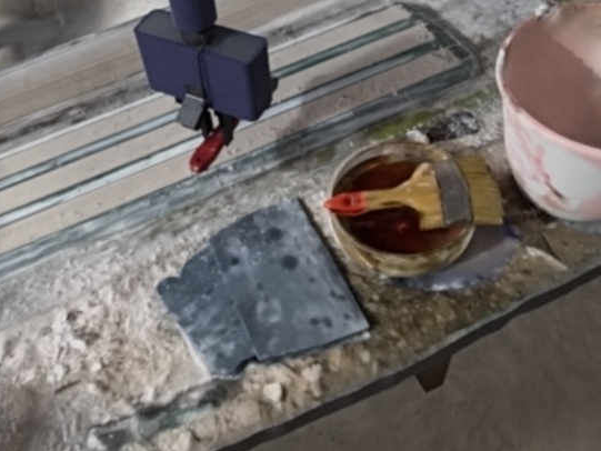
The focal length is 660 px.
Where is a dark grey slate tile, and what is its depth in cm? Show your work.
Pixel: (279, 286)
Edge pixels: (188, 337), (331, 257)
Span in pixels = sqrt((331 - 188)**2 + (337 - 257)**2) = 164 px
Physical span ~ 19.4 cm
Depth = focal length * physical span / span in pixels = 660 * 19.4 / 164 = 78.1 cm
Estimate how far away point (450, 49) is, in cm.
96.7
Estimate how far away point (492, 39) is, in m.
0.99
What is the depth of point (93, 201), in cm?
87.9
